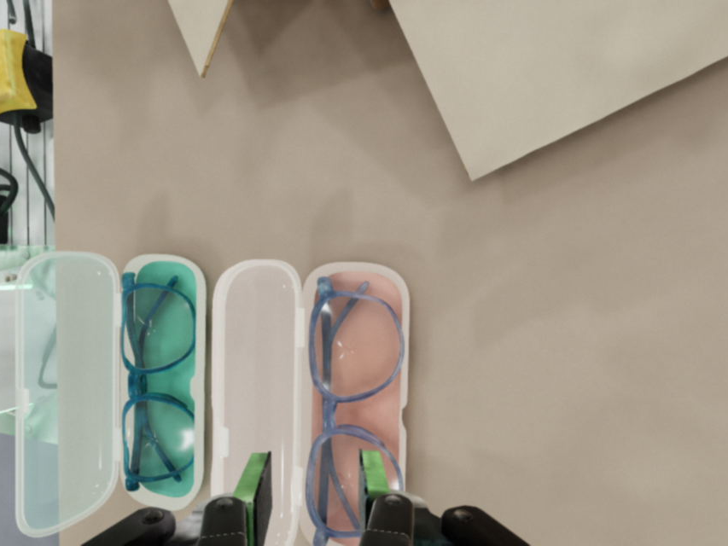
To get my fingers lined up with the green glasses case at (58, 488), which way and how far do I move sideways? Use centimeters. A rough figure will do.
17 cm to the left, roughly.
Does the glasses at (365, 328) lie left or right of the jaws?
That's right.
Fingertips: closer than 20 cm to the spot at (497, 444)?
yes
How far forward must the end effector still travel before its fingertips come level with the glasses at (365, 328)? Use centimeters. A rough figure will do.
About 6 cm, forward only.
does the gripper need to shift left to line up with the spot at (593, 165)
no
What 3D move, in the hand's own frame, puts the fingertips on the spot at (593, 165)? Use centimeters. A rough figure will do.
The fingertips will meet the spot at (593, 165) after a gripper-frame move of 13 cm to the right, 13 cm up and 4 cm forward.
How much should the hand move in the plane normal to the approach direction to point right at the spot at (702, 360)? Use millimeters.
You'd move 174 mm to the right and 41 mm up.
